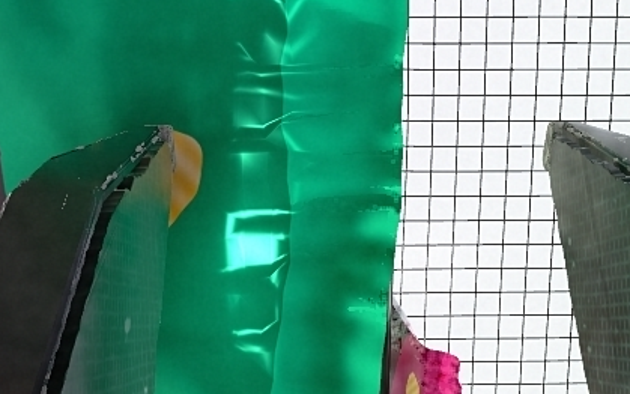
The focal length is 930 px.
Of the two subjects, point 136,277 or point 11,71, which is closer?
point 136,277

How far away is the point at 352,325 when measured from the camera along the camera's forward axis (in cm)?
11.1

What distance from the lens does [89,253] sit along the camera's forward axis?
6.8 centimetres

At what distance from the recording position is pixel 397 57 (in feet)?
0.35

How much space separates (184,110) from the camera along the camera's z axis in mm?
105

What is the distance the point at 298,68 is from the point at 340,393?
39 mm

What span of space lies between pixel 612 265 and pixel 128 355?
0.04 meters

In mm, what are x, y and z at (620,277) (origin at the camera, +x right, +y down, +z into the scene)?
(27, 7, 81)

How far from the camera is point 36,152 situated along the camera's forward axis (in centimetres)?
10.9

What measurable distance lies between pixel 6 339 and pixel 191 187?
0.157 ft

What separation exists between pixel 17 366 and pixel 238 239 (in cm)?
5.2

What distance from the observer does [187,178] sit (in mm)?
107

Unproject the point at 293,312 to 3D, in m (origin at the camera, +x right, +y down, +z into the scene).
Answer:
(-0.003, 0.014, 0.113)

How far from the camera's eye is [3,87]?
10.7 centimetres

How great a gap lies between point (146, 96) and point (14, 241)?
0.04 m

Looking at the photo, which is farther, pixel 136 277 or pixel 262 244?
pixel 262 244

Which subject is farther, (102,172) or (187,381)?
(187,381)

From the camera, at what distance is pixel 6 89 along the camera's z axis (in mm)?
107

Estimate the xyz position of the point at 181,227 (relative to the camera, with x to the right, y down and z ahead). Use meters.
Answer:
(-0.016, 0.004, 0.108)

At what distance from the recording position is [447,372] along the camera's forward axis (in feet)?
0.86

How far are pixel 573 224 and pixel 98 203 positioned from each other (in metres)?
0.05
